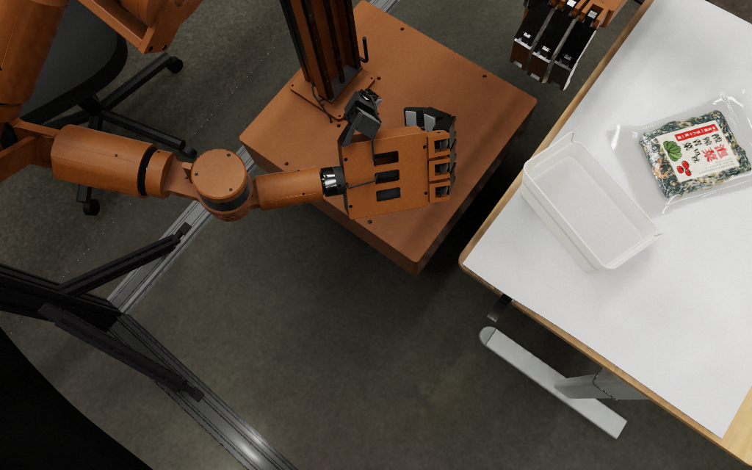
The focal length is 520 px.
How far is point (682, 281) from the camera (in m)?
0.925
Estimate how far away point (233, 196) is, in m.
0.630
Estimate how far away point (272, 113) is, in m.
1.476
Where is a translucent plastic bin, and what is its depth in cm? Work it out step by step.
Pixel: (573, 195)
Edge pixels: (541, 151), (629, 259)
Size in pixels = sqrt((629 - 541)^2 + (259 - 151)^2) = 139 px
Actual size ≈ 23.9 cm
Depth = focal length * actual size / size in pixels = 520 * 23.9 / 139 = 89.4 cm
